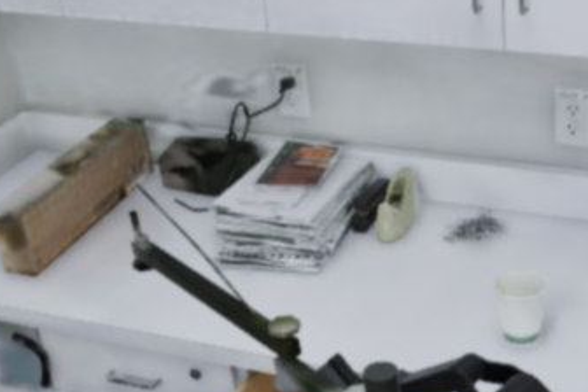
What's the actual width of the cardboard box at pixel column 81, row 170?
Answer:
15 cm
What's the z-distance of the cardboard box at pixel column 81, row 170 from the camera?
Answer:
250 cm
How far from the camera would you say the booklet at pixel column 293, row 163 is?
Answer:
250 cm
